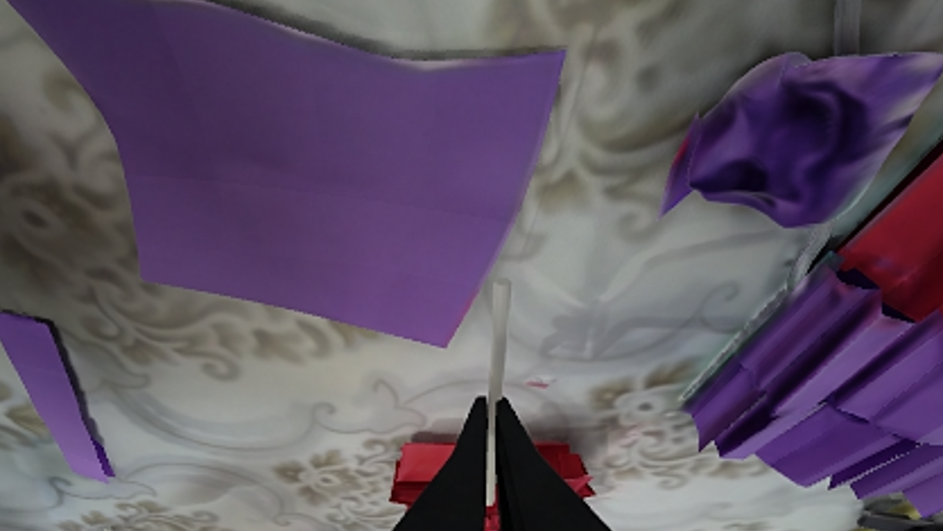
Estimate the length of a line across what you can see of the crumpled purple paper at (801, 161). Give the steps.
Actual span ≈ 5.0 cm
Edge pixels: (801, 54), (801, 228)
Span in the image = 228 - 54 = 174 px
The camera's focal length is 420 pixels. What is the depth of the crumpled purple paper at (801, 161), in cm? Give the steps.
Distance = focal length * actual span / span in the image = 420 * 5.0 / 174 = 12.1 cm
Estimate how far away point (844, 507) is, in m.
0.33
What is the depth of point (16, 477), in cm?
29.7
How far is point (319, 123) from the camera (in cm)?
14.5
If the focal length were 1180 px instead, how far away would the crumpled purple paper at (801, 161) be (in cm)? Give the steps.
Distance = focal length * actual span / span in the image = 1180 * 5.0 / 174 = 33.9 cm
